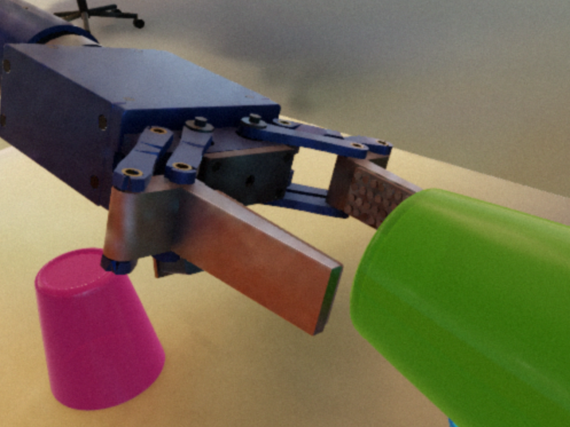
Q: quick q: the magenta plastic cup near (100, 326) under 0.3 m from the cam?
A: No.
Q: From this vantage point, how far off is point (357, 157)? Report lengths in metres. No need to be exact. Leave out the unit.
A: 0.28
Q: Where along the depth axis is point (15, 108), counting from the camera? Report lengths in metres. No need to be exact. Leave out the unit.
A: 0.29
